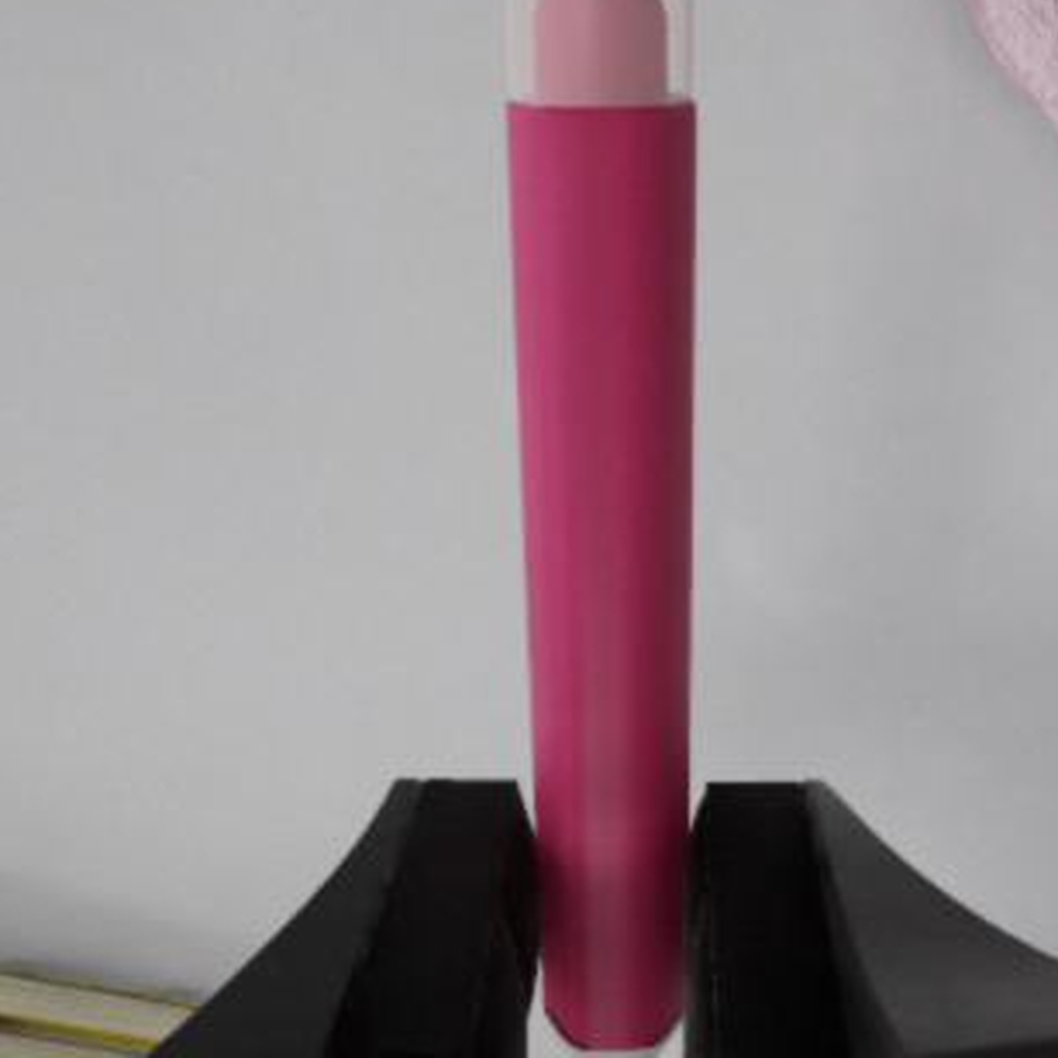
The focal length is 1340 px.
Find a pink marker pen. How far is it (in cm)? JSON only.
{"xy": [625, 242], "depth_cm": 9.9}
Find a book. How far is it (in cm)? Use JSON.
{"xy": [1, 987], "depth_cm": 35.0}
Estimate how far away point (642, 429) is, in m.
0.10
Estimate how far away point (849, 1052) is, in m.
0.09
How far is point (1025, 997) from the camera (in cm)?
7.8
